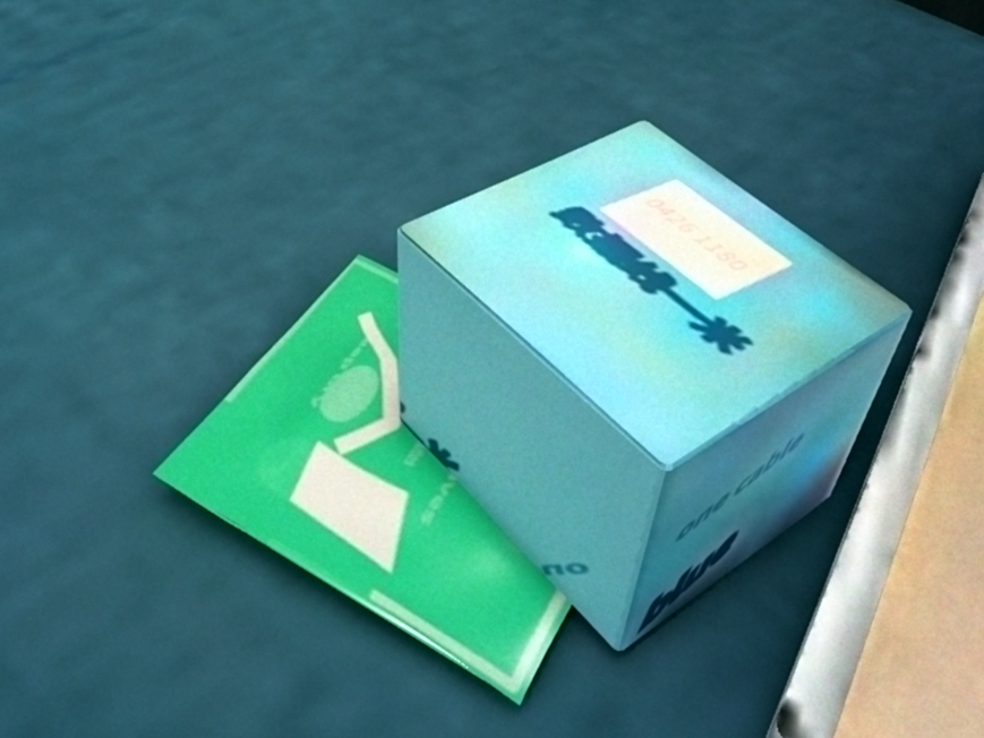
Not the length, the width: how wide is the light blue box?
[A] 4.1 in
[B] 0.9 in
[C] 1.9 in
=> A
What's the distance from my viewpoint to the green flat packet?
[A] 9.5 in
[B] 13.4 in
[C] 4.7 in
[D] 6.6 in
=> A
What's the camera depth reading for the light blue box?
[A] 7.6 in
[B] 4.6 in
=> A
